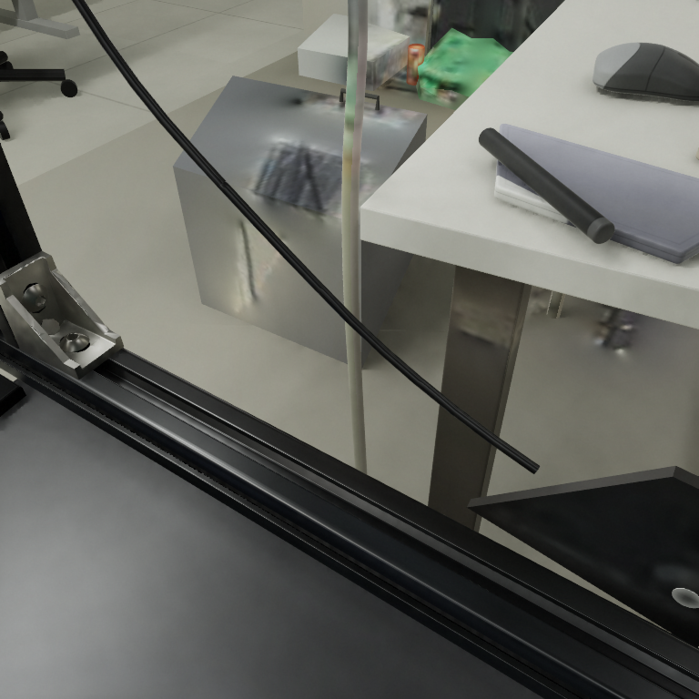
Quick one: the mouse near (637, 69) or the black pen near (521, 163), which is farther out from the camera?
=> the mouse
Give me the depth of the spot at pixel (10, 477).
=> 201 mm
What distance is the spot at pixel (304, 492) from the camera at?
=> 170 mm
quick q: the spot at pixel (228, 439) farther from cam than the spot at pixel (55, 410)?
=> no
